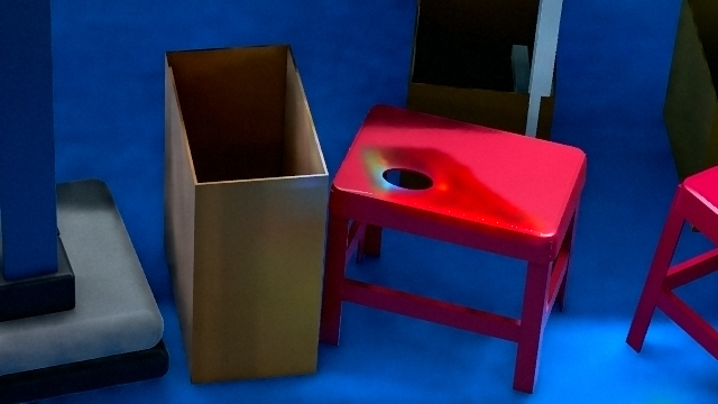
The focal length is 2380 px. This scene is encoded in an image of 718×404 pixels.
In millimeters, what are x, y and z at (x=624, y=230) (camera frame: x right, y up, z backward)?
(562, -61, -5047)

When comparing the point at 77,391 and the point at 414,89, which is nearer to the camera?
the point at 77,391

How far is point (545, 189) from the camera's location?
4.505 m

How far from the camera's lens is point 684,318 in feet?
15.076

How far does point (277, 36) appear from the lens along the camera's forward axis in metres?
5.535

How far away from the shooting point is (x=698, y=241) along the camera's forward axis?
5032mm

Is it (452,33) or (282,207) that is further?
(452,33)

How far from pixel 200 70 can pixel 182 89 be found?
0.055 m

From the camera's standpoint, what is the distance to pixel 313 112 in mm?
5311

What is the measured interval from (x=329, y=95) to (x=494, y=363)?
929 mm

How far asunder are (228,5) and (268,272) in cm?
132.0

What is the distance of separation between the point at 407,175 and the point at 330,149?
0.286m

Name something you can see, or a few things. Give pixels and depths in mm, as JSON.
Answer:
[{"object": "red stool", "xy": [515, 214], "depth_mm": 4439}, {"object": "tall cardboard carton", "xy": [273, 161], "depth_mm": 4825}]

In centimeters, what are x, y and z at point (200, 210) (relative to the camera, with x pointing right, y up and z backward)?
(-28.8, -1.5, -433.2)

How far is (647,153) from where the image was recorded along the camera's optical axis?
17.274 feet

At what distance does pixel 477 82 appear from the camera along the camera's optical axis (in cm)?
532.7

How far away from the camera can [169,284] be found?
4.826m
